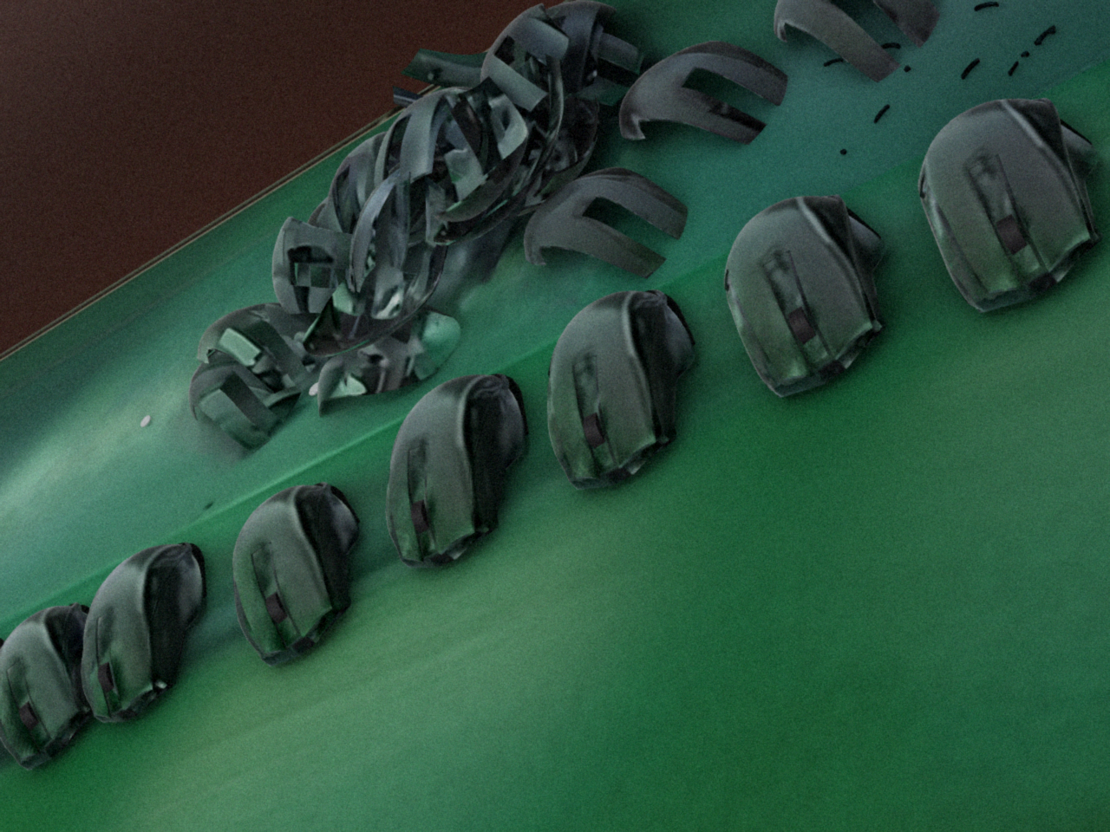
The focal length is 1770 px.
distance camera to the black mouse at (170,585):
98.5 centimeters
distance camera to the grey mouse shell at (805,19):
89.0 centimeters
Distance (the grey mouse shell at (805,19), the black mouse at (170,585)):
46.0 centimeters
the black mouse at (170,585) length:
10.9 centimeters
